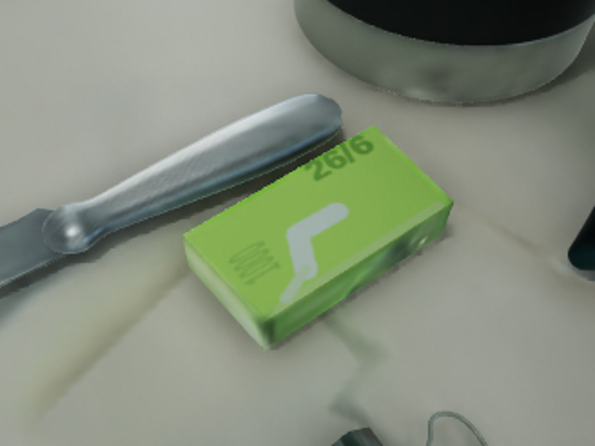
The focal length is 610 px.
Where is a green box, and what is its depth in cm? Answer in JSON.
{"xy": [381, 220], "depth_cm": 16.3}
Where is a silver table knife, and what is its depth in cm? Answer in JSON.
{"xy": [115, 209], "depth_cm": 17.4}
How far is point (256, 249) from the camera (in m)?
0.16
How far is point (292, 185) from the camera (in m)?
0.17
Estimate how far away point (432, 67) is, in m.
0.20
